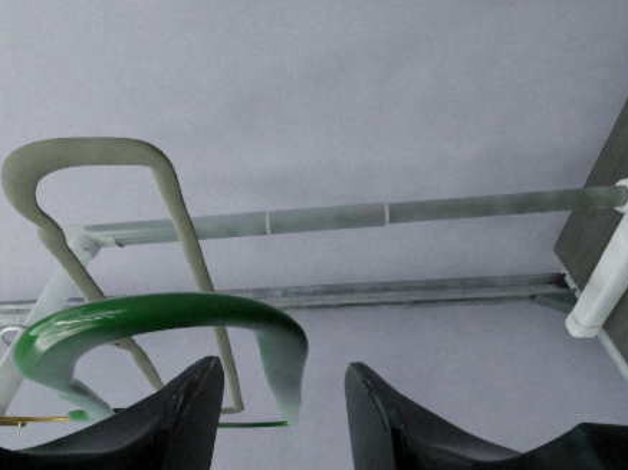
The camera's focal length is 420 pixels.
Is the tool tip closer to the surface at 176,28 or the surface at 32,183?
The nearer one: the surface at 32,183.
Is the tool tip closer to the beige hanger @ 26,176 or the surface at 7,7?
The nearer one: the beige hanger @ 26,176.
